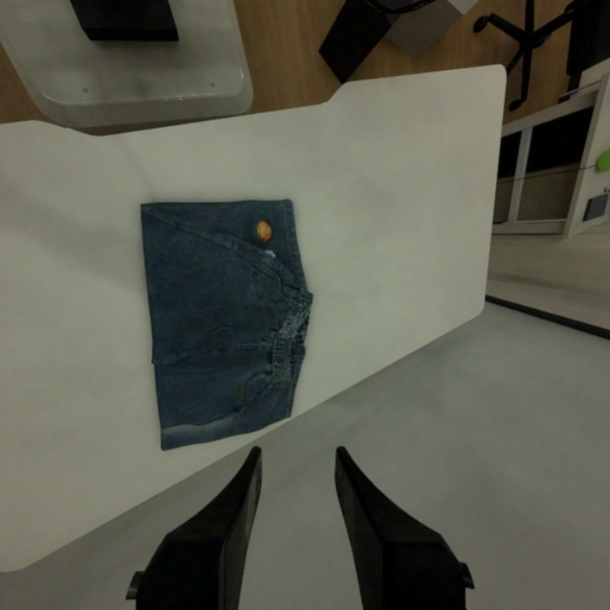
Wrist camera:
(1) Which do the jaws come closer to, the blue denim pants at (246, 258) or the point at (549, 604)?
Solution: blue denim pants
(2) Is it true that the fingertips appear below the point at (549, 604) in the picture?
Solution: no
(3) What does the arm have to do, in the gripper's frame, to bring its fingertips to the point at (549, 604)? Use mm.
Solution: 292 right, then 247 down, then 112 forward
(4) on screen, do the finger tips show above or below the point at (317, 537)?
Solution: above
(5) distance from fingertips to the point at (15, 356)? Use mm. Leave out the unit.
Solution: 406
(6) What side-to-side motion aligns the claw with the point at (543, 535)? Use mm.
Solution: 336 right
